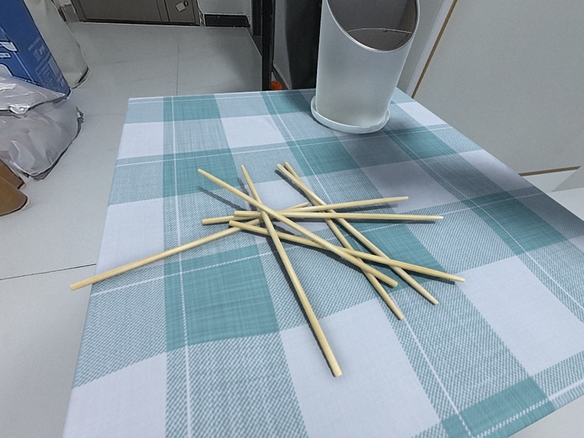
Q1. which is nearer, the point at (17, 45) or the point at (221, 219)
A1. The point at (221, 219).

Q2. what is distance of the wooden chopstick seen at (374, 282) to the camera
A2. Around 20.1 cm.

Q3. How far off is the wooden chopstick seen at (374, 282) from the point at (325, 78)?
A3. Around 26.9 cm.

Q4. what depth is the point at (286, 258) at
A4. Around 19.9 cm.

Q5. The point at (325, 78) — depth?
A5. Around 33.3 cm.

Q6. What distance separates the point at (378, 92) from the camera?
A6. Around 32.5 cm.

Q7. I'm trying to tell which is farther from the camera, the point at (47, 49) or the point at (296, 21).
A7. The point at (47, 49).

